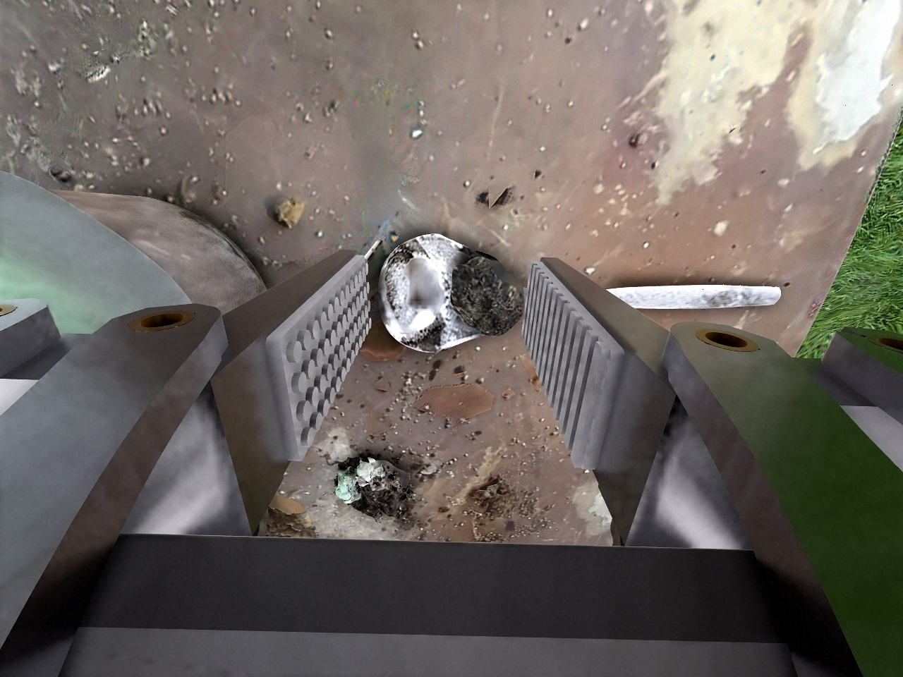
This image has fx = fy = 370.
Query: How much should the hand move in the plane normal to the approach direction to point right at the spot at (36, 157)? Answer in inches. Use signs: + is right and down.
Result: -7.3, -1.4
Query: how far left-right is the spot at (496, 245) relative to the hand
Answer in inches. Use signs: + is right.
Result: +0.9
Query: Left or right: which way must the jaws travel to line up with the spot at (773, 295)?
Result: right
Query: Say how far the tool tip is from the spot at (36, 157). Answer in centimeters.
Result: 20.7
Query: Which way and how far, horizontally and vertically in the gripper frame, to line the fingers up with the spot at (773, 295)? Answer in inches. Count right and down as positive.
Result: +7.0, +1.2
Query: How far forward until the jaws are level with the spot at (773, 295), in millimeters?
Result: 97
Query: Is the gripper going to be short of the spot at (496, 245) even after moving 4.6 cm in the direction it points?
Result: yes
